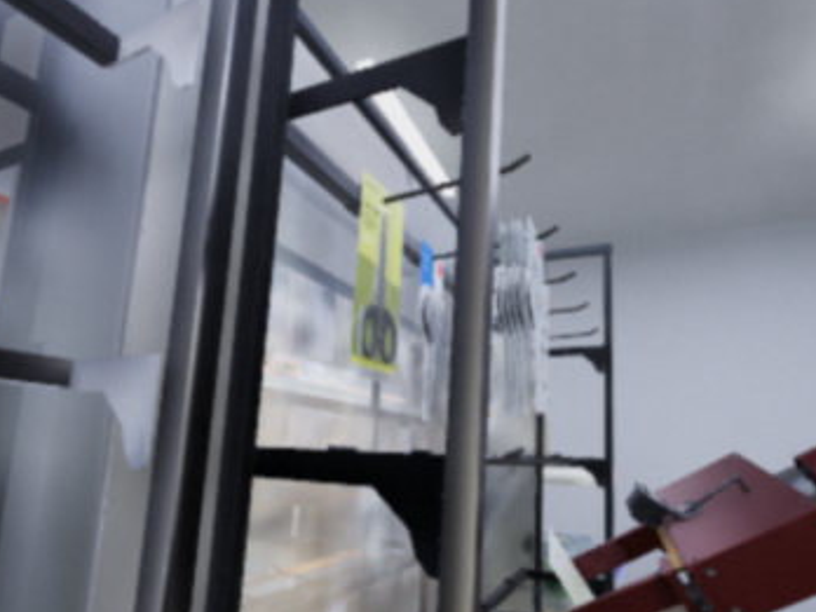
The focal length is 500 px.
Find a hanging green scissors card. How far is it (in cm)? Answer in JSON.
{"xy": [381, 275], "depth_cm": 50.3}
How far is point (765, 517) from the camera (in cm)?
30.6
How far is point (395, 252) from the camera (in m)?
0.542
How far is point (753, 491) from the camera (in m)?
0.346
